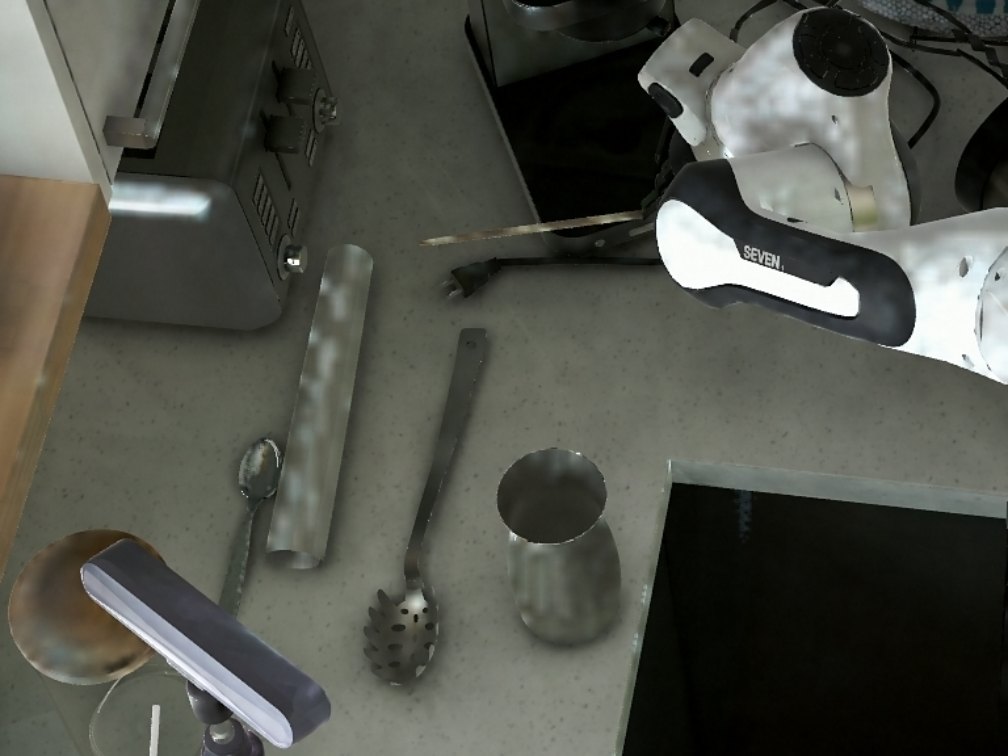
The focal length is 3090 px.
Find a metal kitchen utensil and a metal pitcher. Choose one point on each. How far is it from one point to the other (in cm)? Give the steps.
Metal kitchen utensil: at (466, 378), depth ≈ 249.2 cm
Metal pitcher: at (553, 502), depth ≈ 233.0 cm
Difference in the image plane ≈ 11.5 cm
Depth difference = 249.2 - 233.0 = 16.2 cm
Straight-line distance = sqrt(difference in the image plane^2 + depth difference^2) = sqrt(11.5^2 + 16.2^2) = 19.9 cm
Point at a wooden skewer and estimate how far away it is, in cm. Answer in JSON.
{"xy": [542, 226], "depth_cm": 242.0}
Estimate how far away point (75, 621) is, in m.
2.176
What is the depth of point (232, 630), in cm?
174.2
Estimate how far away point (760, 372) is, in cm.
247.2
